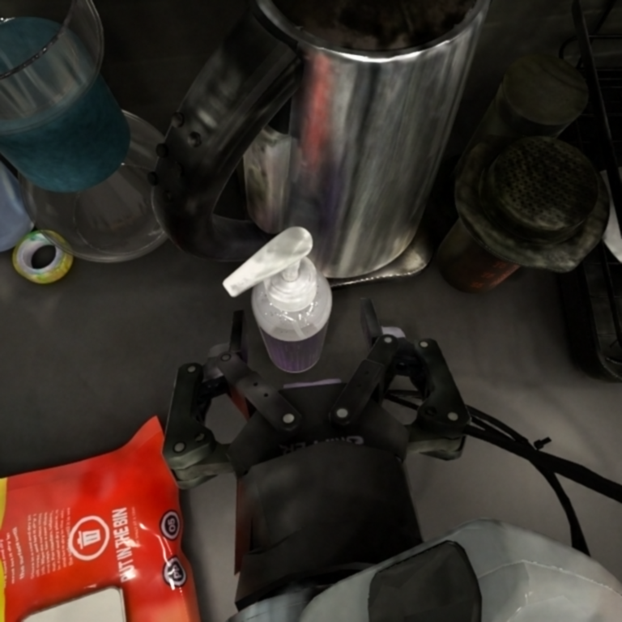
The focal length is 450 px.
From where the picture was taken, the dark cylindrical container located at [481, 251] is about 340 mm away.
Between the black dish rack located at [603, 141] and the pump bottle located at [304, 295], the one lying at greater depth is the black dish rack.
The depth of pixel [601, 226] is 300 mm.
